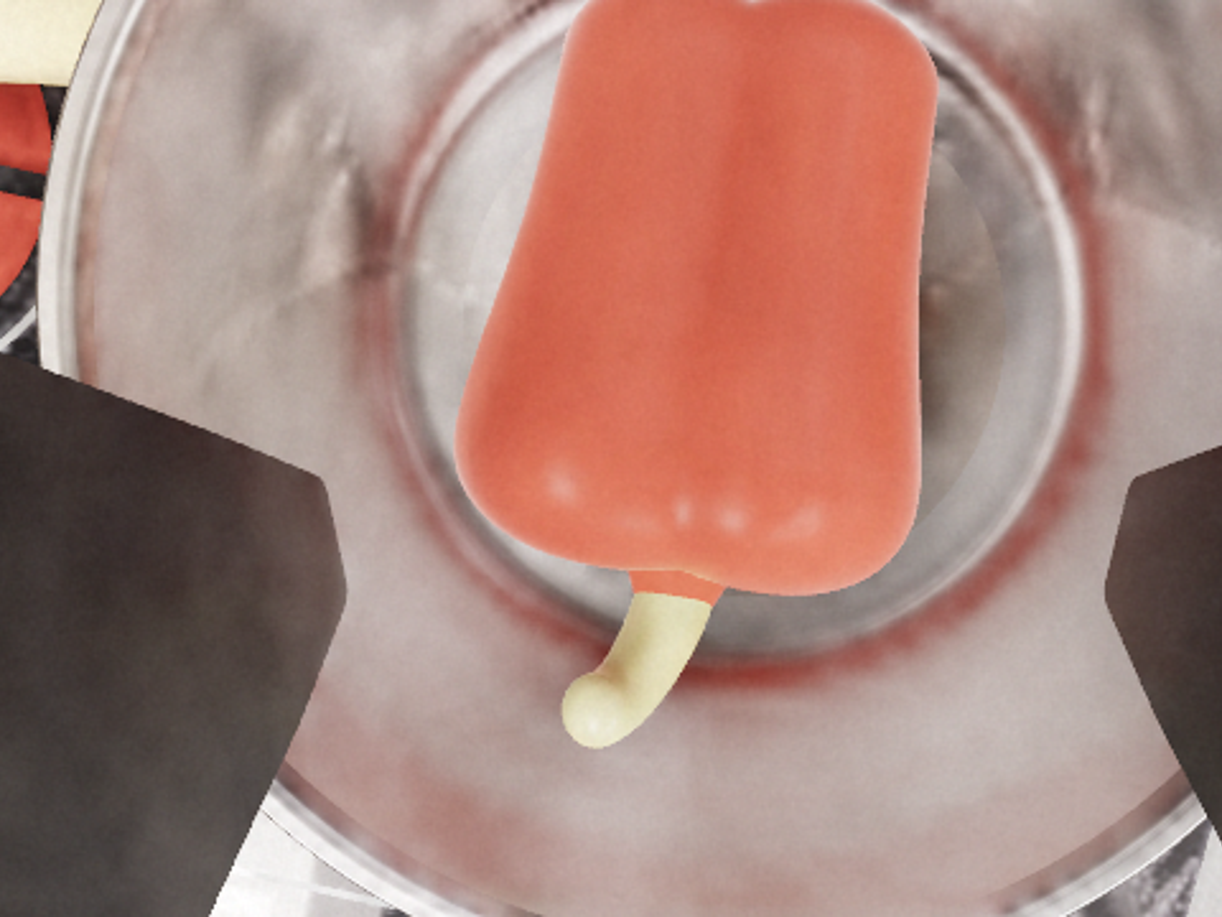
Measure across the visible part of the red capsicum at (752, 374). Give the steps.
True size ≈ 4.1 cm
Edge pixels: (474, 362), (918, 382)
Size in the image = √((918 - 474)² + (382 - 362)²) = 444 px
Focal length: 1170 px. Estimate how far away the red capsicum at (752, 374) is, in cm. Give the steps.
Depth = focal length · true size / size in the image = 1170 · 4.1 / 444 = 10.8 cm
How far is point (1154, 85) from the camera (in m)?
0.12
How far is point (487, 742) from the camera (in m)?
0.13
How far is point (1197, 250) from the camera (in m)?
0.13
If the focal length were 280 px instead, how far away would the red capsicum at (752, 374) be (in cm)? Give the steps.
Depth = focal length · true size / size in the image = 280 · 4.1 / 444 = 2.6 cm
